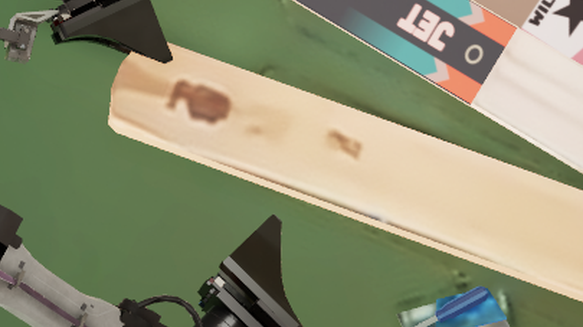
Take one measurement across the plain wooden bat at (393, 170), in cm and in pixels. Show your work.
Physical size ~ 11.2 cm
Opposite edges: (374, 226), (409, 128)
Size in the image = sqrt((409 - 374)**2 + (226 - 128)**2) = 104 px
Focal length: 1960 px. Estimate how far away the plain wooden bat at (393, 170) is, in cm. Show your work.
Depth = focal length * physical size / size in the image = 1960 * 11.2 / 104 = 211.1 cm
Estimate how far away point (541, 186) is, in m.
2.060
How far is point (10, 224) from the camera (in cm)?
173.9
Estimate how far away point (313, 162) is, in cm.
206.3
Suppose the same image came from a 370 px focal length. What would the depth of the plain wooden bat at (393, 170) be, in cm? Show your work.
Depth = focal length * physical size / size in the image = 370 * 11.2 / 104 = 39.8 cm
